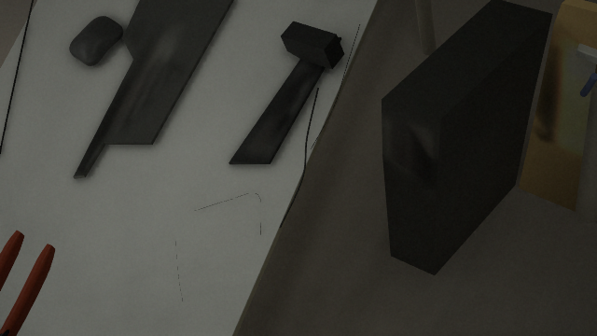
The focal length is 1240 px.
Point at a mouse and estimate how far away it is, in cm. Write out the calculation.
Position in the image: (95, 37)
Endpoints: (77, 59), (113, 20)
Span in the image = √((113 − 77)² + (59 − 20)²) = 53 px
Actual span ≈ 10.5 cm
Depth = focal length × actual span ÷ span in the image = 1240 × 10.5 ÷ 53 = 245.7 cm
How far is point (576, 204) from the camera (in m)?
2.835
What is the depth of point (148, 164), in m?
2.297
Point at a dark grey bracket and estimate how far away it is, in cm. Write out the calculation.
Position in the image: (282, 115)
Endpoints: (263, 164), (319, 28)
Span in the image = √((319 − 263)² + (164 − 28)²) = 147 px
Actual span ≈ 26.5 cm
Depth = focal length × actual span ÷ span in the image = 1240 × 26.5 ÷ 147 = 223.5 cm
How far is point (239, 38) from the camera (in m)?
2.375
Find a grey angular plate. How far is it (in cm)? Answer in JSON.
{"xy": [172, 26], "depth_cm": 239.3}
